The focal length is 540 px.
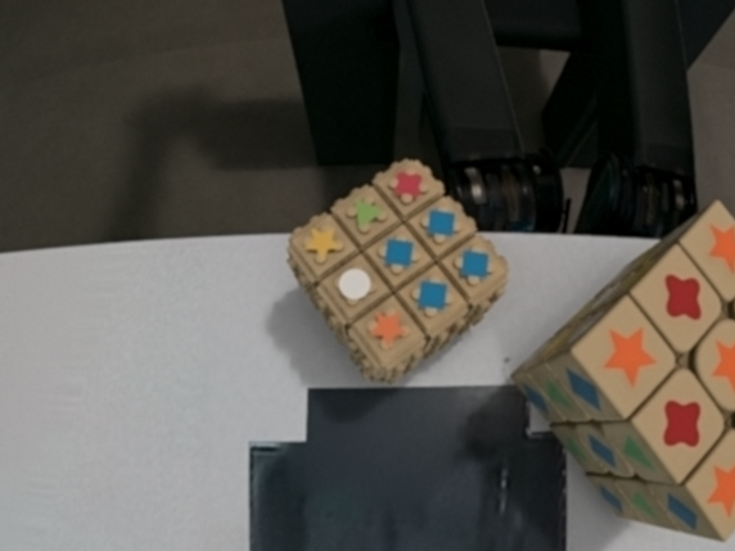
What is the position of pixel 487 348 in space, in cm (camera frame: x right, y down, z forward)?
(5.7, 3.4, 24.7)

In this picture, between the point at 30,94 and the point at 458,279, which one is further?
the point at 30,94

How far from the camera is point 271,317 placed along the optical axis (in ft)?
0.83

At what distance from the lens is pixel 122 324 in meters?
0.25

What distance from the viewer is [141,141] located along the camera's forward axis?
1156mm

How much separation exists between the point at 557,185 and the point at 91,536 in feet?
1.62

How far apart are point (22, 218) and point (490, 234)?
4.063ft

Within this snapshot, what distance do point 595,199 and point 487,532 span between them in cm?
44.5

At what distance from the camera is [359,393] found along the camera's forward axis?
0.793 ft

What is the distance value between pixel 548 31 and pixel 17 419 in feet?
2.50

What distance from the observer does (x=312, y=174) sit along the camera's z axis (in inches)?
43.95

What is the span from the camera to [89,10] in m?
1.31

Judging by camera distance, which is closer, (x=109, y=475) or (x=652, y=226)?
(x=109, y=475)

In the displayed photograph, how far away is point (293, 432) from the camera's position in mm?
237

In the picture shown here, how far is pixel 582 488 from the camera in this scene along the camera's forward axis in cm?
22.7

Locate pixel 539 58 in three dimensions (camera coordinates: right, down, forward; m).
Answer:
(0.417, -0.540, 1.205)

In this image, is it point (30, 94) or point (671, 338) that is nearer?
point (671, 338)

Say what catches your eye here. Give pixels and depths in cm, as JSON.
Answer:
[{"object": "bigger cube", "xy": [670, 360], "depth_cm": 15.7}]
